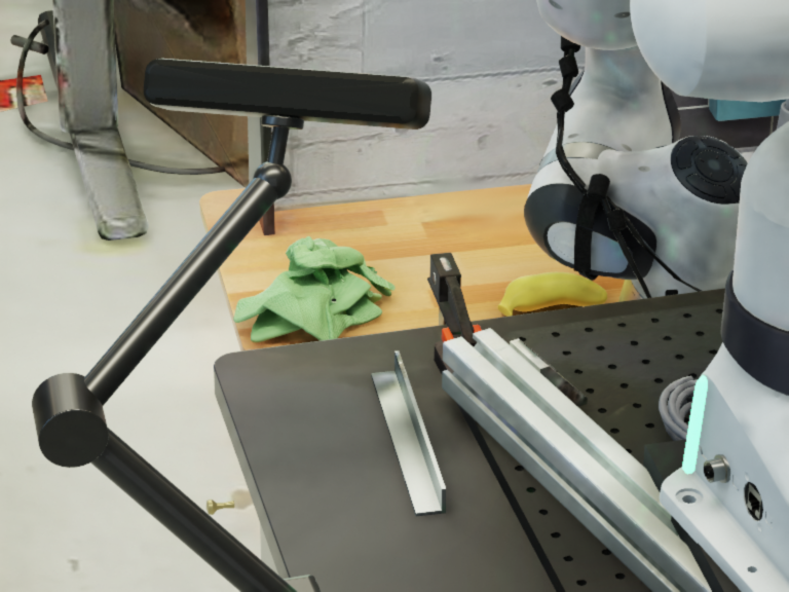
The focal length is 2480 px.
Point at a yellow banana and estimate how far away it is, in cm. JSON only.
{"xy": [541, 296], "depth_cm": 215.0}
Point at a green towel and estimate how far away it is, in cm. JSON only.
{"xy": [335, 293], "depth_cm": 213.9}
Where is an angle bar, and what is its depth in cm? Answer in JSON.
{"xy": [420, 473], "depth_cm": 166.1}
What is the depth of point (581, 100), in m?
2.024
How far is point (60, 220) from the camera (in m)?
3.456
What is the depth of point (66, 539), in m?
2.828
